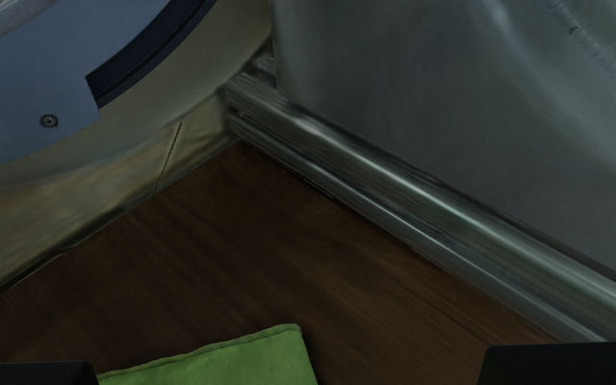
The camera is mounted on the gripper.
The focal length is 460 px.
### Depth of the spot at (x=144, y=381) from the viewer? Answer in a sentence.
The spot at (x=144, y=381) sits 6.9 inches from the camera.

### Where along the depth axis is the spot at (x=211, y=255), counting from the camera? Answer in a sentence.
The range from the camera to the spot at (x=211, y=255) is 8.7 inches.

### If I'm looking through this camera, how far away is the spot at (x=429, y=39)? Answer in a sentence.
Looking through the camera, the spot at (x=429, y=39) is about 6.2 inches away.

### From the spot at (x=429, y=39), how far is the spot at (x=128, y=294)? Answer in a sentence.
Going straight from the spot at (x=429, y=39) to the spot at (x=128, y=294) covers 6.5 inches.

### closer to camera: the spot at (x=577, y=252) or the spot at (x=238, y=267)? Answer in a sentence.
Out of the spot at (x=577, y=252) and the spot at (x=238, y=267), closest to the camera is the spot at (x=577, y=252).

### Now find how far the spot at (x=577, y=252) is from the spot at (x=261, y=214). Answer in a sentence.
The distance of the spot at (x=261, y=214) from the spot at (x=577, y=252) is about 5.5 inches.

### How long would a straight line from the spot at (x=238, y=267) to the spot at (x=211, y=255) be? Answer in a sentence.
The actual distance between the spot at (x=238, y=267) and the spot at (x=211, y=255) is close to 0.6 inches.

